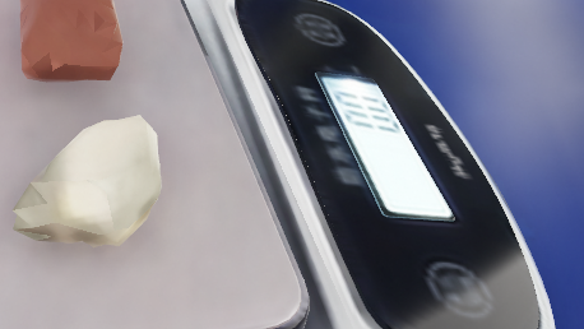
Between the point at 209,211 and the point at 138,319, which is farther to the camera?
the point at 209,211

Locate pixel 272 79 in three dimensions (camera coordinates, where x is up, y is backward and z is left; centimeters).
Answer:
(2.2, -23.7, 0.5)

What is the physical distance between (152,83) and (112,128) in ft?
0.130

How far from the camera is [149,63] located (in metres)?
0.221

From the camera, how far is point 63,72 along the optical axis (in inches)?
8.01

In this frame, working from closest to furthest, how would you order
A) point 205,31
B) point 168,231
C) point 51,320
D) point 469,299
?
point 51,320
point 168,231
point 469,299
point 205,31

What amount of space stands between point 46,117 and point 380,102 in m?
0.092

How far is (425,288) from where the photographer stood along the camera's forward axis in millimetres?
201

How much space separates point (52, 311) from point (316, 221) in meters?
0.067

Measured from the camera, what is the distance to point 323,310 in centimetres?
19.1

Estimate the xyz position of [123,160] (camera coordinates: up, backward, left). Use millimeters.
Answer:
(1, -172, 32)

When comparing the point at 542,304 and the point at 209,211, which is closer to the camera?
the point at 209,211

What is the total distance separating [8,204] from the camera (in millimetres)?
180

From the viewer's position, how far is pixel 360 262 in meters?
0.198

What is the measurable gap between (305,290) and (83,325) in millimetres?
43

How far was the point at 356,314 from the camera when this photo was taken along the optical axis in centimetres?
19.1

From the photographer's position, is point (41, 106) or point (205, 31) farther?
point (205, 31)

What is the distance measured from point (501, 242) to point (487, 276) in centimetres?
1.5

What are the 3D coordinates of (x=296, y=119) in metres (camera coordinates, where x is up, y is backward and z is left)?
(0.011, -0.228, -0.001)

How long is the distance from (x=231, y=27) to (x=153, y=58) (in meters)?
0.037

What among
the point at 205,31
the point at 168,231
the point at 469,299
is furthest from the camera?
the point at 205,31

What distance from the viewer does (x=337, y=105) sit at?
0.787 ft

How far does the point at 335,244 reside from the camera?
20.4 cm
